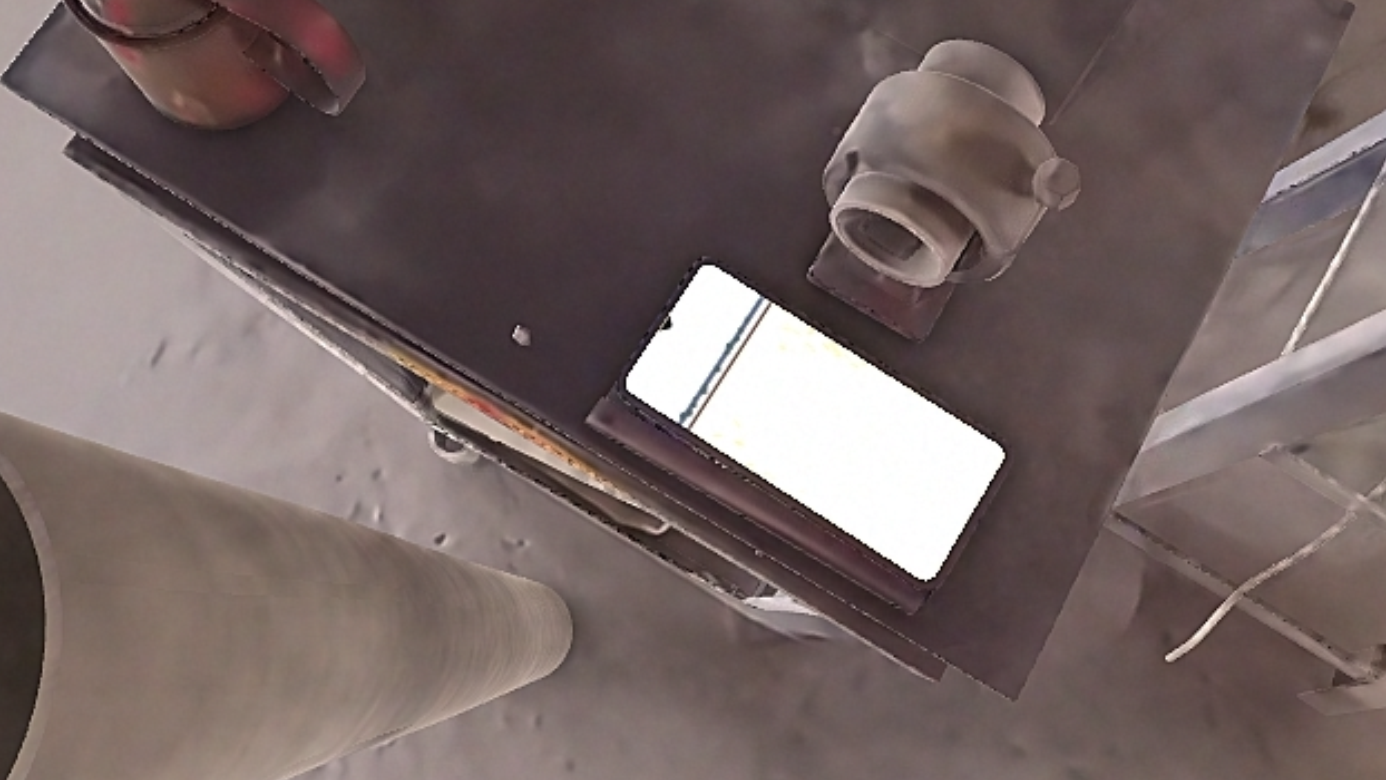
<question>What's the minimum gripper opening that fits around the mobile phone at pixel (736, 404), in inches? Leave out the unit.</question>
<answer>3.5</answer>
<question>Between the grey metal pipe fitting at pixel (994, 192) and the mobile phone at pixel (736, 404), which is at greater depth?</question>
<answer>mobile phone</answer>
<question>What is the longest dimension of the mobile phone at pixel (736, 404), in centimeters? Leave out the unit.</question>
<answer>16.5</answer>
